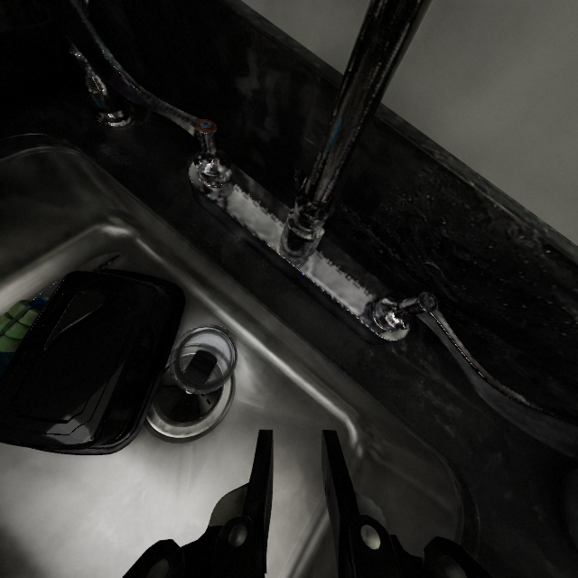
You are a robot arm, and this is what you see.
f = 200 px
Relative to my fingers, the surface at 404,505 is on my right.
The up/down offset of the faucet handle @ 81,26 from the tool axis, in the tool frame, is 239 mm up.
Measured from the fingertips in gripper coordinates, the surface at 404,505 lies 116 mm right, 152 mm down and 92 mm forward.
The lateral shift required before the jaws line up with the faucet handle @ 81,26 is 131 mm left.
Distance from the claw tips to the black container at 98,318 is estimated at 268 mm.
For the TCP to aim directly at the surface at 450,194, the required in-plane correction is 105 mm right and 143 mm up.
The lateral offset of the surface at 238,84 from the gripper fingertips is 48 mm left.
